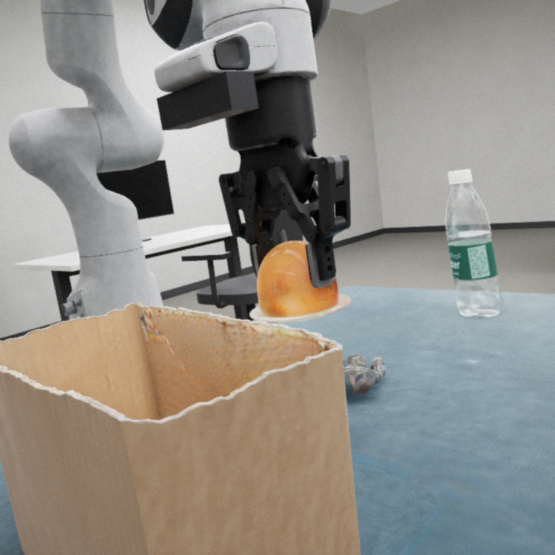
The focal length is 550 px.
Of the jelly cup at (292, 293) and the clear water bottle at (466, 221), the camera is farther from the clear water bottle.
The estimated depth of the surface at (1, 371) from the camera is 12.6 in.
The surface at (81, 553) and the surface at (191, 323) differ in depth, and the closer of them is the surface at (81, 553).
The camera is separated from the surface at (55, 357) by 16.5 in.
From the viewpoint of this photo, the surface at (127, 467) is 8.9 in away.
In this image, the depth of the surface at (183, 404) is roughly 17.3 in.
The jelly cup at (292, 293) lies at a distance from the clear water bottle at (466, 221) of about 17.3 in.
